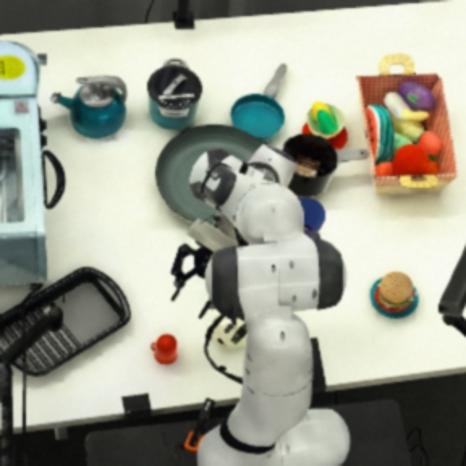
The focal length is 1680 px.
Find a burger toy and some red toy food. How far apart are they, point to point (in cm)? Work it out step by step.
Burger toy: pixel (398, 300), depth ≈ 331.2 cm
Red toy food: pixel (402, 159), depth ≈ 343.4 cm
Difference across the image ≈ 28.3 cm
Depth difference = 343.4 - 331.2 = 12.2 cm
Total distance = √(difference across the image² + depth difference²) = √(28.3² + 12.2²) = 30.8 cm
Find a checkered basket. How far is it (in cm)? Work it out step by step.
Pixel: (387, 186)
Edge pixels: (394, 53), (418, 193)
Apparent size = √((418 - 394)² + (193 - 53)²) = 142 px
Actual size ≈ 31.0 cm
Distance from the camera = focal length × actual size / apparent size = 1680 × 31.0 / 142 = 366.8 cm
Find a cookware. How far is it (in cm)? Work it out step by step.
Pixel: (180, 80)
Edge pixels: (147, 87), (202, 87)
Apparent size = 202 - 147 = 55 px
Actual size ≈ 11.1 cm
Distance from the camera = focal length × actual size / apparent size = 1680 × 11.1 / 55 = 339.1 cm
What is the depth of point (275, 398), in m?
2.617
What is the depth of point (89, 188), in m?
3.394
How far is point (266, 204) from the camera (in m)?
2.637
